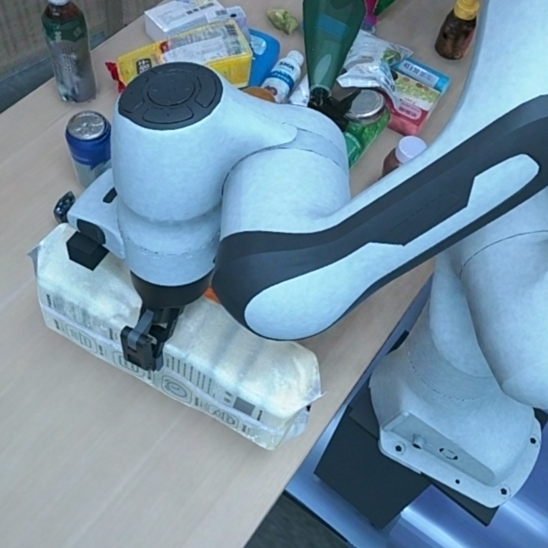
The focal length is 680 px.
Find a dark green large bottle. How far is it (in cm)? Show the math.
Pixel: (330, 15)
Opposite edges: (302, 19), (354, 42)
Span in pixels = sqrt((354 - 302)^2 + (42 - 19)^2) = 57 px
True span: about 9.8 cm
Depth = focal length * true span / span in pixels = 680 * 9.8 / 57 = 116.9 cm
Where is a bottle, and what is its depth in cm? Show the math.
Pixel: (71, 21)
Opposite edges: (50, 55), (89, 48)
Span in pixels = sqrt((89 - 50)^2 + (55 - 48)^2) = 40 px
True span: about 6.0 cm
Depth = focal length * true span / span in pixels = 680 * 6.0 / 40 = 102.0 cm
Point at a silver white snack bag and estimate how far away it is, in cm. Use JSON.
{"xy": [365, 49], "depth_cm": 116.3}
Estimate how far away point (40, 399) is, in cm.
83.8
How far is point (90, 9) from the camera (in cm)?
211.6
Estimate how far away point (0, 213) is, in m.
0.99
